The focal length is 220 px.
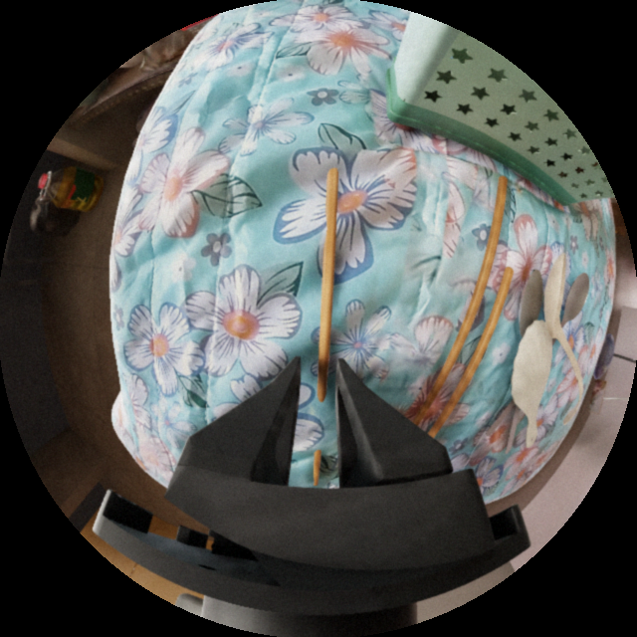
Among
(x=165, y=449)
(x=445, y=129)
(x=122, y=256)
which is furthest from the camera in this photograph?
(x=165, y=449)

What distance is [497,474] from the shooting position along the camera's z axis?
0.15 metres

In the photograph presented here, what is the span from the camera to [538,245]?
0.340 ft

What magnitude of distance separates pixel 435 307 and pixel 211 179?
14.4 cm

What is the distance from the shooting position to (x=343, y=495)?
0.108 ft

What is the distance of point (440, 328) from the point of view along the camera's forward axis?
0.395 ft

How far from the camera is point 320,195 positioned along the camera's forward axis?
0.10m

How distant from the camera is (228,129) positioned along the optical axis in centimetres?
8.7

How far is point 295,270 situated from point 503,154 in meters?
0.17

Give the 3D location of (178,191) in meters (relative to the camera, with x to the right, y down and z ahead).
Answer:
(-0.079, -0.072, 0.093)

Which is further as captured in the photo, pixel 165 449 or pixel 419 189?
pixel 165 449

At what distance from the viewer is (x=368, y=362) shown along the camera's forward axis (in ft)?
0.41

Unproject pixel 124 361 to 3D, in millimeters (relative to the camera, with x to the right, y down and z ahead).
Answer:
(-154, 34, 126)

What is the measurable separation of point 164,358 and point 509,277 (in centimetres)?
23.8

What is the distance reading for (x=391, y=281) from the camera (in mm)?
116

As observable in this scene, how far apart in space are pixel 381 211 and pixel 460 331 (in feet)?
0.28

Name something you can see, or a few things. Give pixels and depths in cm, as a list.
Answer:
- white rice paddle (528, 398): 11.2 cm
- beige soup spoon (552, 287): 8.8 cm
- metal spoon (528, 317): 11.5 cm

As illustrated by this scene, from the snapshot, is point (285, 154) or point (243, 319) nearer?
point (285, 154)
